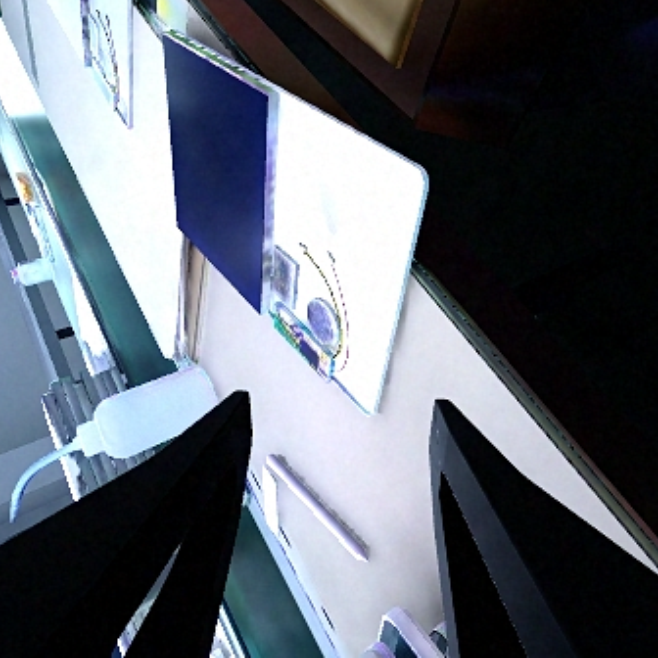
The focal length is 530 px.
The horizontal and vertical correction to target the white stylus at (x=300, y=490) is 4.1 centimeters to the left and 24.8 centimeters down.
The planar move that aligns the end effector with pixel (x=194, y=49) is 9.9 centimeters to the left and 5.4 centimeters up.
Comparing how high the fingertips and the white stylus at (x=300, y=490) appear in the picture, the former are higher.
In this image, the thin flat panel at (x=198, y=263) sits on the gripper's left.
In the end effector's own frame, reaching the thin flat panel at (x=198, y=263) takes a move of 13.9 centimeters to the left, 12.2 centimeters down and 32.3 centimeters forward.
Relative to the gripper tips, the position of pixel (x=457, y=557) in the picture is lower.
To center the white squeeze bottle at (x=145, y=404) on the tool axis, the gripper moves 19.8 centimeters to the left and 25.4 centimeters down.
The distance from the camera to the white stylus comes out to 40.2 centimeters.
